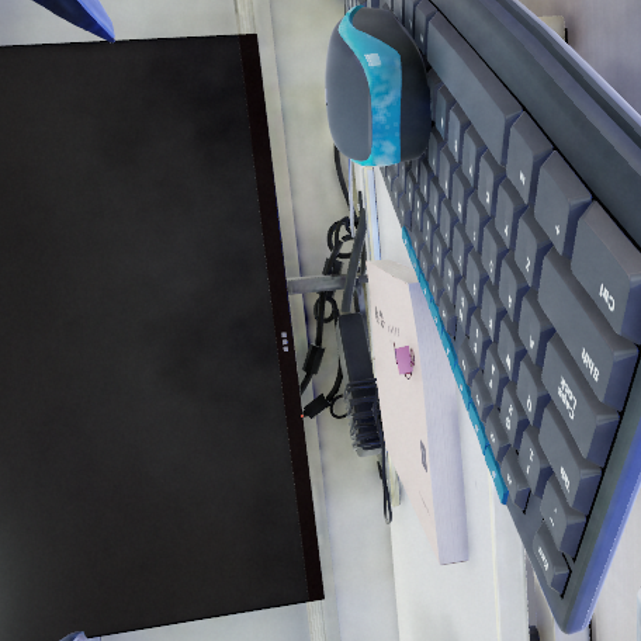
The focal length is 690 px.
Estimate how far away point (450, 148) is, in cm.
25.0
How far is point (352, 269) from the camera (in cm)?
67.8
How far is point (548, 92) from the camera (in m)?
0.168
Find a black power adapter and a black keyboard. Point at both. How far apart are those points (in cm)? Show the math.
Black power adapter: pixel (359, 364), depth ≈ 68.1 cm
Black keyboard: pixel (567, 214), depth ≈ 15.5 cm
Difference in the image plane ≈ 11.0 cm
Depth difference = 68.1 - 15.5 = 52.6 cm
Straight-line distance = sqrt(difference in the image plane^2 + depth difference^2) = sqrt(11.0^2 + 52.6^2) = 53.7 cm
